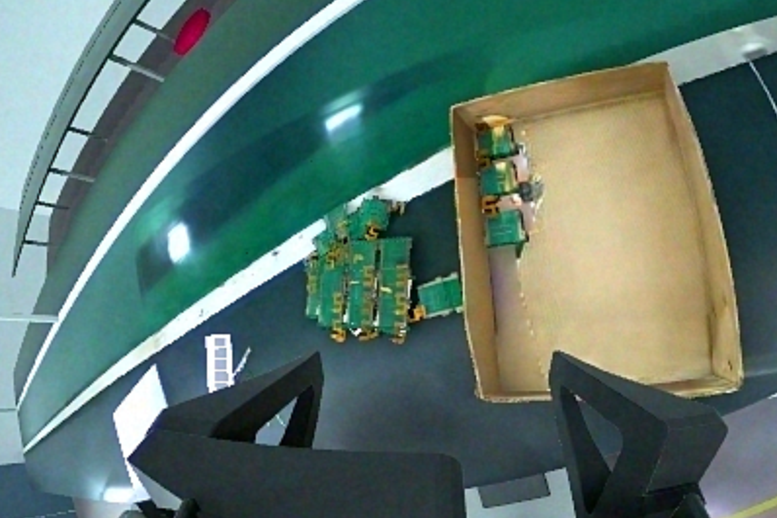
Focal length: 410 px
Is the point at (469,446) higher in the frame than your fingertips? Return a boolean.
False.

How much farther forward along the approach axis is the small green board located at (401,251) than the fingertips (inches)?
The small green board located at (401,251) lies ahead of the gripper tips, along the gripper axis, by 15.7 in.

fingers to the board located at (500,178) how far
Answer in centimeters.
The gap from the gripper tips to the board located at (500,178) is around 38.4 cm.

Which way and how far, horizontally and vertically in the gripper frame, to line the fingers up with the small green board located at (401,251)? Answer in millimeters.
Aligning the claw with the small green board located at (401,251) in the gripper's frame takes 42 mm left and 98 mm down.

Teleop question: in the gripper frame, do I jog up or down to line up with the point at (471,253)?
For pointing at the point at (471,253), the required vertical shift in gripper coordinates is down.

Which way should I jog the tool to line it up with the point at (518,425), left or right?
To line up with the point at (518,425), the gripper must shift right.

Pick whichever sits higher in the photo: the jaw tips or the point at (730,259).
The point at (730,259) is higher in the photo.

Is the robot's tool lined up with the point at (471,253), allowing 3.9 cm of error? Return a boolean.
False

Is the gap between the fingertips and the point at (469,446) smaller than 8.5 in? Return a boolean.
False

